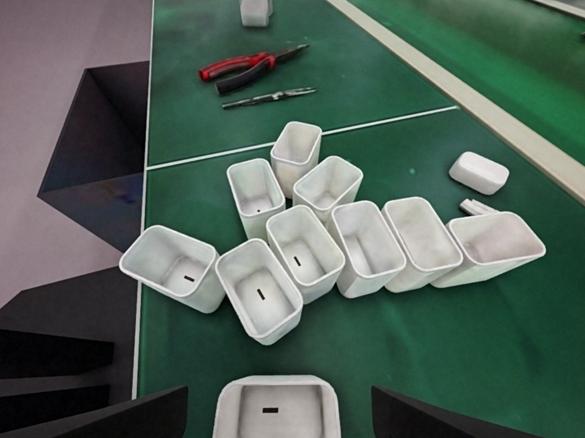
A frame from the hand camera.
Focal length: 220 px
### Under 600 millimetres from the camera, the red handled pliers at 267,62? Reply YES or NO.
YES.

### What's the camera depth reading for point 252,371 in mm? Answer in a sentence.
Its depth is about 125 millimetres.

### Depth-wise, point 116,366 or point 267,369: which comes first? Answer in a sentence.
I'd say point 267,369.

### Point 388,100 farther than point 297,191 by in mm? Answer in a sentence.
Point 388,100 sits 123 millimetres further back.

